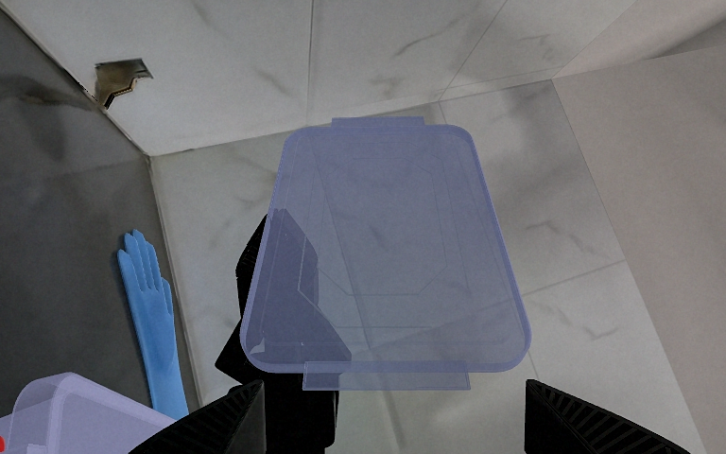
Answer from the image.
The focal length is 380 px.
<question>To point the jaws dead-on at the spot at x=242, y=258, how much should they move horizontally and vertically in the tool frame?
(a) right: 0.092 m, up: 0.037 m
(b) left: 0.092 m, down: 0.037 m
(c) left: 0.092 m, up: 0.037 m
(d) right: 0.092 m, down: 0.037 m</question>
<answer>c</answer>
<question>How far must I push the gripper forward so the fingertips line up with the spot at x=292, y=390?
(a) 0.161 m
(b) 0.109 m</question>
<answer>b</answer>
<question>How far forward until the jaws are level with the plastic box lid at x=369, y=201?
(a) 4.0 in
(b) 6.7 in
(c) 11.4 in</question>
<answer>a</answer>
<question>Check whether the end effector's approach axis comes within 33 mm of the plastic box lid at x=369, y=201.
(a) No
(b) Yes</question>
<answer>a</answer>
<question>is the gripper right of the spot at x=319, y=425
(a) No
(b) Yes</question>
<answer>b</answer>
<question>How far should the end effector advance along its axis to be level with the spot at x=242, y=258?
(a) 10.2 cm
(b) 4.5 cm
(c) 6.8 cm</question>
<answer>a</answer>
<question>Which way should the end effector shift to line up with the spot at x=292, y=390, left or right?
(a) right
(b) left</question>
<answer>b</answer>
